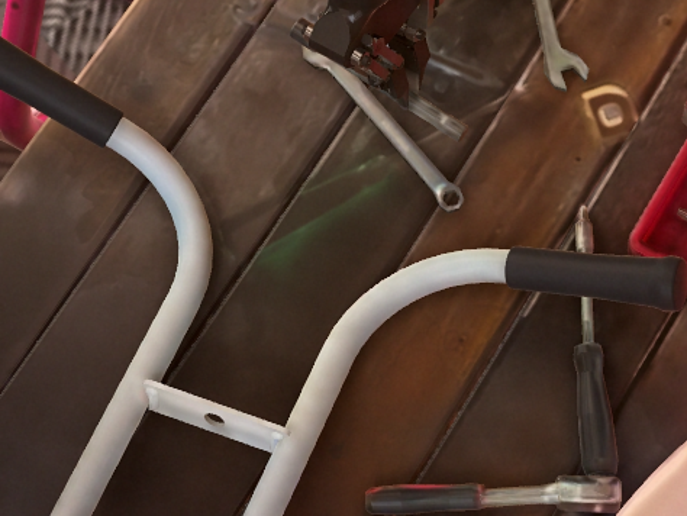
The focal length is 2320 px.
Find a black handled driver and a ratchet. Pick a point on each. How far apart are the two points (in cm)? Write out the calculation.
Black handled driver: at (605, 452), depth ≈ 132.9 cm
Ratchet: at (603, 489), depth ≈ 132.3 cm
Offset in the image plane ≈ 2.0 cm
Depth offset = 132.9 - 132.3 = 0.6 cm
Total distance = √(offset in the image plane² + depth offset²) = √(2.0² + 0.6²) = 2.1 cm
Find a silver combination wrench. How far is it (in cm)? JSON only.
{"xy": [363, 94], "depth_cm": 143.2}
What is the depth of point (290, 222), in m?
1.41
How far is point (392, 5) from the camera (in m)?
1.24
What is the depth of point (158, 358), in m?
1.33
